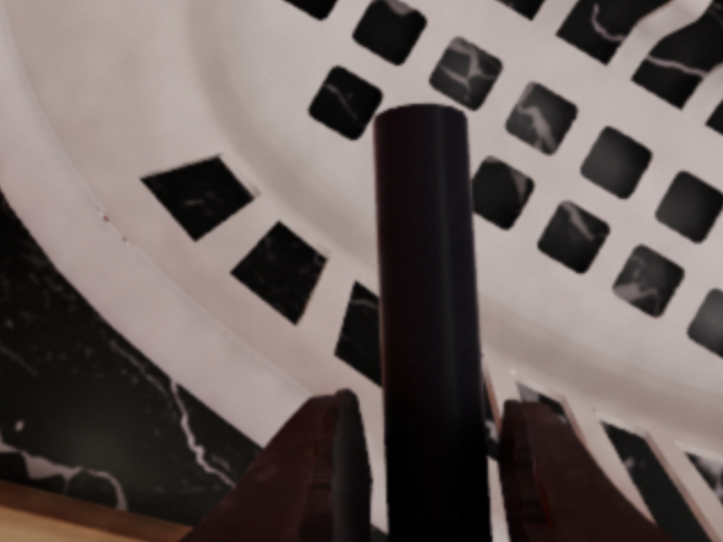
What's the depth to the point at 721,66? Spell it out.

thirty-six centimetres

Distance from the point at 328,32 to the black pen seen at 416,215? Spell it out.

twenty-three centimetres

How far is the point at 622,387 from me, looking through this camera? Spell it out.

thirty-seven centimetres

